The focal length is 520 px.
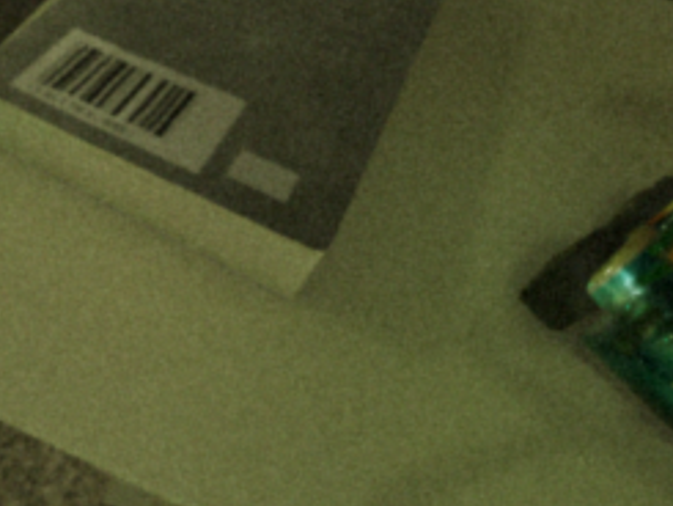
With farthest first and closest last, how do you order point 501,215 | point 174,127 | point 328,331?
point 501,215 → point 328,331 → point 174,127

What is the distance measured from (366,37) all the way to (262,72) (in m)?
0.037

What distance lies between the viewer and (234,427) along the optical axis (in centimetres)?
12.9

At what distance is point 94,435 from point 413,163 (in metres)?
0.121

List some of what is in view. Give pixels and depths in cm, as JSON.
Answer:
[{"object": "grey book", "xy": [201, 17], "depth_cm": 14.3}]

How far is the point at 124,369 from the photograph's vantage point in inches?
5.02

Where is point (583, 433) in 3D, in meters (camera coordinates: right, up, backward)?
(0.056, -0.040, -0.151)

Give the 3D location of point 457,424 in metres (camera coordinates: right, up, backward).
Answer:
(0.026, -0.039, -0.144)

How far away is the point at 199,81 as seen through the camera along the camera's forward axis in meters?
0.132

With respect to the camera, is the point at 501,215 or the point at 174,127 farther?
the point at 501,215

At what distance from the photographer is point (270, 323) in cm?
14.2

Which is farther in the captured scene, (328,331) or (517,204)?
(517,204)

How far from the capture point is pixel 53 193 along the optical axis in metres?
0.140

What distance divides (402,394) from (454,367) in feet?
0.054

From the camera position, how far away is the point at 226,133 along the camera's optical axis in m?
0.126

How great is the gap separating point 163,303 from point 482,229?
0.321ft

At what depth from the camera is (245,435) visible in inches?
5.09

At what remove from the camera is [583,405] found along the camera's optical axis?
0.506 feet
